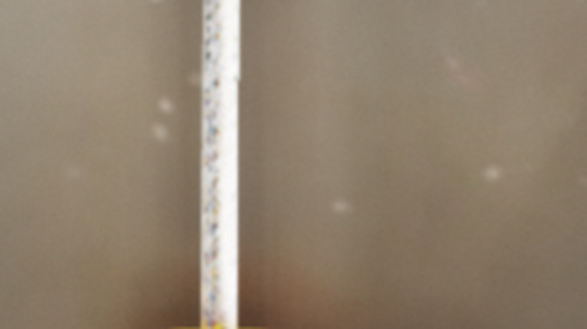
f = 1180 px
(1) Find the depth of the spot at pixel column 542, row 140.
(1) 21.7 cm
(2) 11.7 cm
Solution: 2
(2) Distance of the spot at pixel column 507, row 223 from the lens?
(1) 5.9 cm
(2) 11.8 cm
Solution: 2
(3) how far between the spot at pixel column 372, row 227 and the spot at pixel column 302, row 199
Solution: 0.7 cm
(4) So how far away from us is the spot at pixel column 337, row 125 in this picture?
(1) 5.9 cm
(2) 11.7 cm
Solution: 2
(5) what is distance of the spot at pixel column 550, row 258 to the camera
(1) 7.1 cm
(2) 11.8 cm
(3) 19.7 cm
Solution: 2
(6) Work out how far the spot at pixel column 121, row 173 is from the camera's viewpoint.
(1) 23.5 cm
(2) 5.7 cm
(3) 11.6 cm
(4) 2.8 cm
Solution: 3
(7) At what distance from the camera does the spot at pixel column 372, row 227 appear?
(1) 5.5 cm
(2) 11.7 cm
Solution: 2
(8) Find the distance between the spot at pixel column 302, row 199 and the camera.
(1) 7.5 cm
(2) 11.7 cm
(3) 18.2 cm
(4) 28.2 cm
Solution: 2
